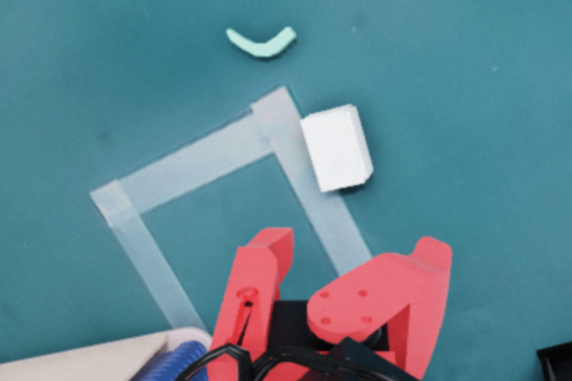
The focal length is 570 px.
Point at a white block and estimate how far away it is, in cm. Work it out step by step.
Pixel: (337, 156)
Edge pixels: (327, 110), (348, 186)
Size in the image = sqrt((348 - 327)**2 + (186 - 110)**2) = 79 px
Real size ~ 3.3 cm
Distance = focal length * real size / size in the image = 570 * 3.3 / 79 = 23.8 cm
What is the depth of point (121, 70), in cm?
26.5
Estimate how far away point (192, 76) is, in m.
0.26
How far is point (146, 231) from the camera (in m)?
0.29
